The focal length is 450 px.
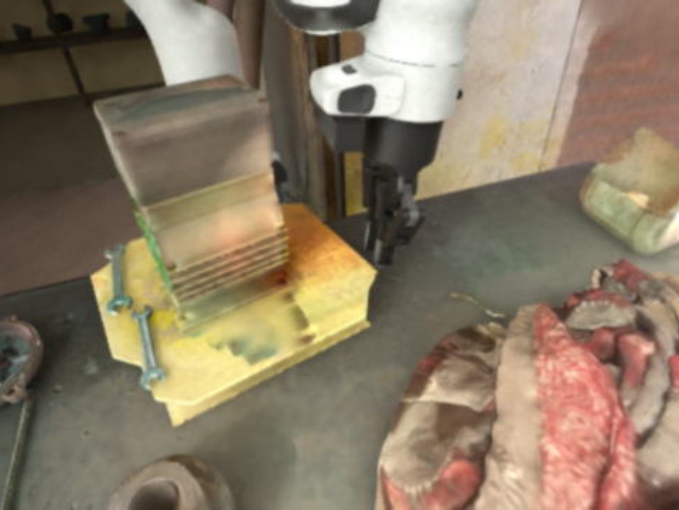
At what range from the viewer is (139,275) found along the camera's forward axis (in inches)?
18.83

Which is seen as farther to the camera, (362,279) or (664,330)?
(362,279)

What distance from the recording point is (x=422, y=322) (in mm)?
475

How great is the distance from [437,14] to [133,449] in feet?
1.40

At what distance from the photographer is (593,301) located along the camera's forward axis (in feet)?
1.23

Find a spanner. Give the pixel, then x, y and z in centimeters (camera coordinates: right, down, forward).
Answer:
(118,288), at (-22.7, 3.4, 45.6)

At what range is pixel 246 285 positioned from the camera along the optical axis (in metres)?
0.45

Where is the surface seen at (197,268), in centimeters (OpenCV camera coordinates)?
(-12.0, 1.1, 37.7)

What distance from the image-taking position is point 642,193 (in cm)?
59.9

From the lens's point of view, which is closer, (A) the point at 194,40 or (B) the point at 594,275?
(B) the point at 594,275

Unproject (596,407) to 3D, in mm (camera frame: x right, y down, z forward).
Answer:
(171, 101, 300)

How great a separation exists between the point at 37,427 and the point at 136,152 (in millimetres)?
272

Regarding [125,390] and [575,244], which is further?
[575,244]

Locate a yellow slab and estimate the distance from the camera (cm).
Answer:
(333, 301), 43.4 cm

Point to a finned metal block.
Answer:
[211,240]

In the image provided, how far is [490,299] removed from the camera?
1.630ft

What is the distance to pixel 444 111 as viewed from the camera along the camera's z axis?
0.39 metres

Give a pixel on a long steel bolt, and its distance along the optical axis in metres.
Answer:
[14, 468], 0.362 metres

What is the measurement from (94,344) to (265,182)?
0.27 meters

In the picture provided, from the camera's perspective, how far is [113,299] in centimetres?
44.3

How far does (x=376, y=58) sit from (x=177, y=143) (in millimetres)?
175
